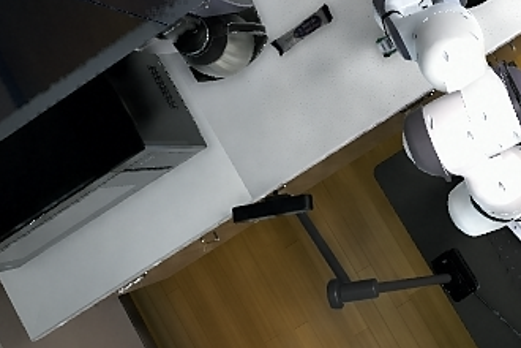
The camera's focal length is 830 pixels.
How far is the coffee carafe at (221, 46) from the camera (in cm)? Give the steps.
Real size ≈ 15.1 cm
Opposite edges: (207, 74), (237, 16)
Size in pixels = √((237 − 207)² + (74 − 16)²) = 65 px
Distance from the camera = focal length × real size ÷ size in pixels = 830 × 15.1 ÷ 65 = 192.8 cm
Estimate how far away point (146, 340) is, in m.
2.863
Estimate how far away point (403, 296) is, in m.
2.753
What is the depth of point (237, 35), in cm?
188.0
